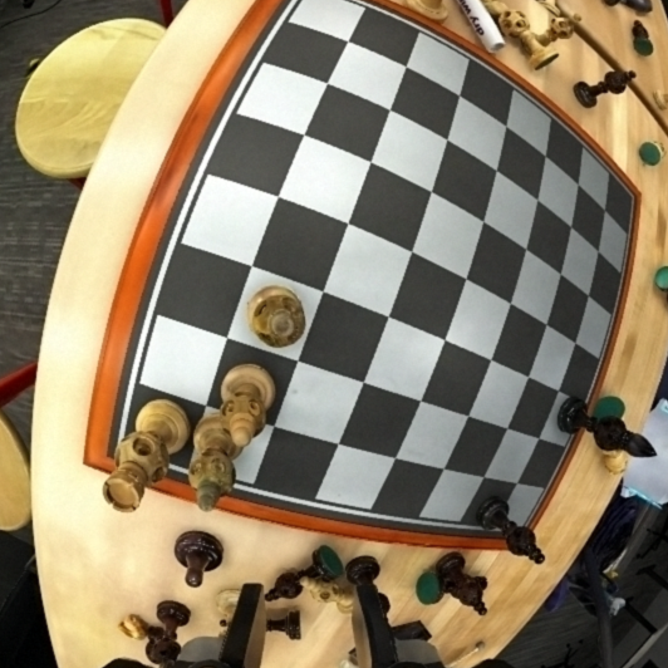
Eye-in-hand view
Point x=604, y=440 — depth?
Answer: 190 millimeters
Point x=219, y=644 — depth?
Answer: 64 millimeters
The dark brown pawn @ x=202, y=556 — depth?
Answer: 197 millimeters
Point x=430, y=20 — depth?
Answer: 180 millimeters
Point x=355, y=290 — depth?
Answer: 190 millimeters
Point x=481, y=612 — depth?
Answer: 196 millimeters
